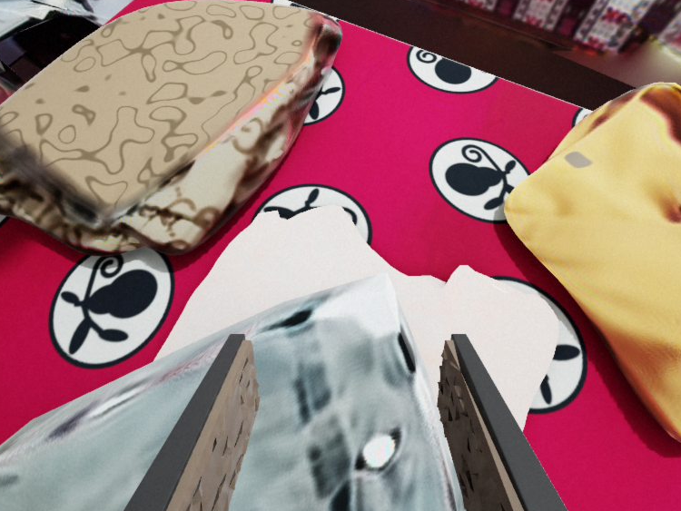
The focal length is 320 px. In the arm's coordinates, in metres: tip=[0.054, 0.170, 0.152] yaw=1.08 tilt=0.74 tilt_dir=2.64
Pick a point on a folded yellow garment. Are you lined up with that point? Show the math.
Folded yellow garment: at (670, 324)
Spot straight below the gripper: (347, 362)
Offset right in the image ≈ 0.250 m
Offset up in the image ≈ 0.025 m
Image right, in the arm's axes = (cos(yaw), sin(yaw)) = (cos(1.08), sin(1.08)) = (0.471, 0.882)
Image up, in the arm's axes = (-sin(yaw), cos(yaw)) = (-0.882, 0.471)
Move = offset right × image right + offset up × image up = 0.250 × (0.471, 0.882) + 0.025 × (-0.882, 0.471) = (0.096, 0.232) m
Goal = tip + move = (0.054, 0.170) + (0.096, 0.232) = (0.150, 0.402) m
Distance to move = √(0.096² + 0.232²) = 0.251 m
Lined up (within 0.02 m)? 0.251 ≥ 0.02, so no
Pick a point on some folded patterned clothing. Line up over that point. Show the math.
Folded patterned clothing: at (143, 83)
Spot straight below the gripper: (347, 362)
Offset right in the image ≈ -0.231 m
Offset up in the image ≈ 0.281 m
Image right, in the arm's axes = (cos(yaw), sin(yaw)) = (cos(1.08), sin(1.08)) = (0.471, 0.882)
Image up, in the arm's axes = (-sin(yaw), cos(yaw)) = (-0.882, 0.471)
Move = offset right × image right + offset up × image up = -0.231 × (0.471, 0.882) + 0.281 × (-0.882, 0.471) = (-0.357, -0.071) m
Goal = tip + move = (0.054, 0.170) + (-0.357, -0.071) = (-0.303, 0.099) m
Distance to move = √((-0.357)² + (-0.071)²) = 0.364 m
Lined up already (within 0.02 m)? 0.364 ≥ 0.02, so no
